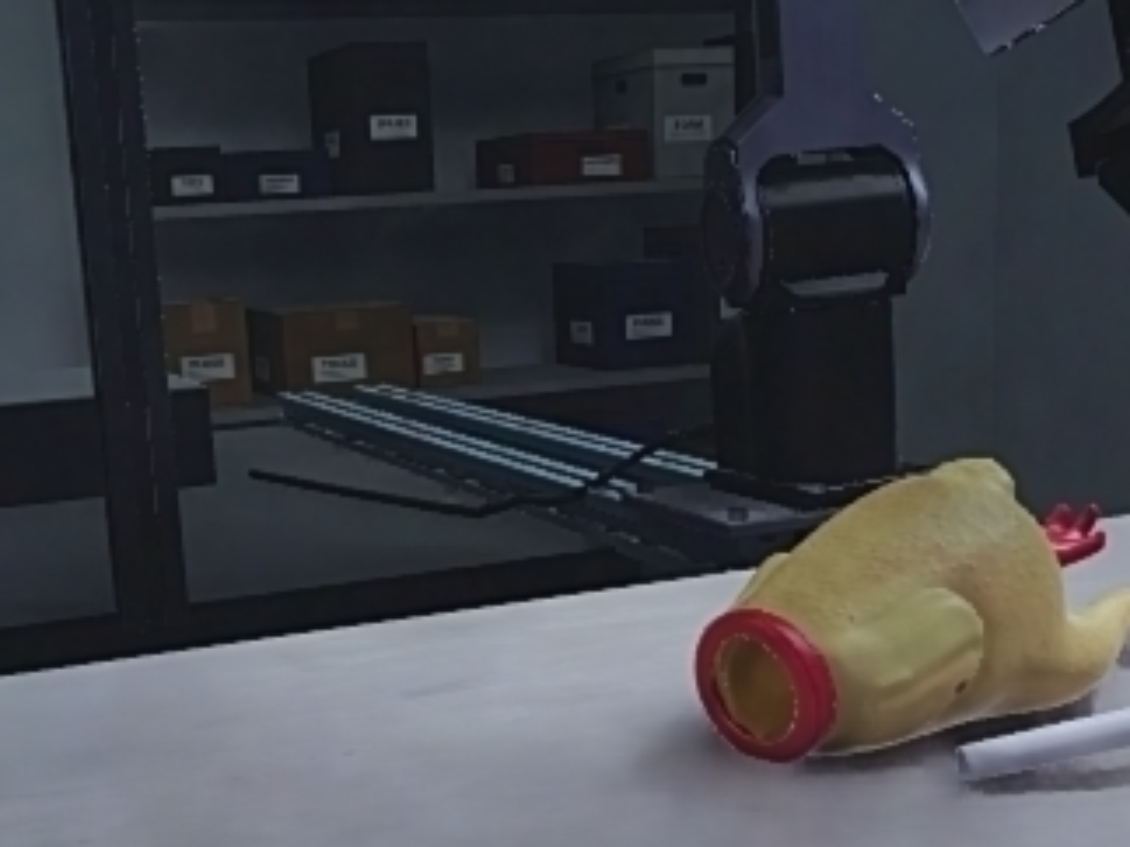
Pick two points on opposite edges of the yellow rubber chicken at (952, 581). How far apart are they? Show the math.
Actual span: about 7.9 cm
Edge pixels: (926, 476), (986, 716)
Span in the image = sqrt((986 - 926)^2 + (716 - 476)^2) = 247 px
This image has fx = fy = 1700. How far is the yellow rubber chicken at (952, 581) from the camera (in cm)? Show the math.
Depth = focal length * actual span / span in the image = 1700 * 7.9 / 247 = 54.4 cm
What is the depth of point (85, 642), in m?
0.839
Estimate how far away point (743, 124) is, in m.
0.790
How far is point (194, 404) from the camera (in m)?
1.177
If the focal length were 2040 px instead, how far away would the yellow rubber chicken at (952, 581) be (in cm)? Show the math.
Depth = focal length * actual span / span in the image = 2040 * 7.9 / 247 = 65.2 cm
